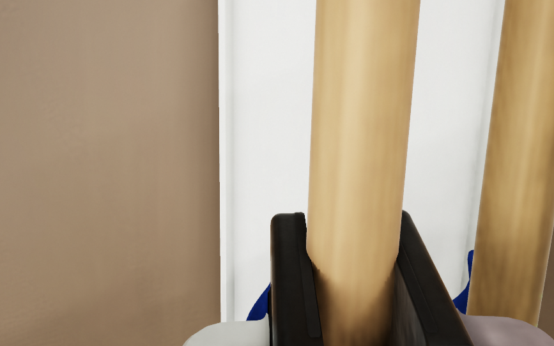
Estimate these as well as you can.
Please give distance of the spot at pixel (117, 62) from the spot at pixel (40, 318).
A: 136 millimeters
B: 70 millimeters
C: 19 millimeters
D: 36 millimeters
A: 136 millimeters
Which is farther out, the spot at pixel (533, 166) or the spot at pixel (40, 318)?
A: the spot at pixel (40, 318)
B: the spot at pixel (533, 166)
A: the spot at pixel (40, 318)
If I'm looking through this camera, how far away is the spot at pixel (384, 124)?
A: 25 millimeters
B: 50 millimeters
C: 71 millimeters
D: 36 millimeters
C: 71 millimeters
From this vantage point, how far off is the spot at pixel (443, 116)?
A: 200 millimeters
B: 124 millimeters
A: 200 millimeters
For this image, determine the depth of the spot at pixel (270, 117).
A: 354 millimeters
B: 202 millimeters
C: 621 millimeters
B: 202 millimeters
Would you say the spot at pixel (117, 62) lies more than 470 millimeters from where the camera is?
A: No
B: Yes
A: No
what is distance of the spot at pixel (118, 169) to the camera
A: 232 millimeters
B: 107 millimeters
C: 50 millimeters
A: 232 millimeters
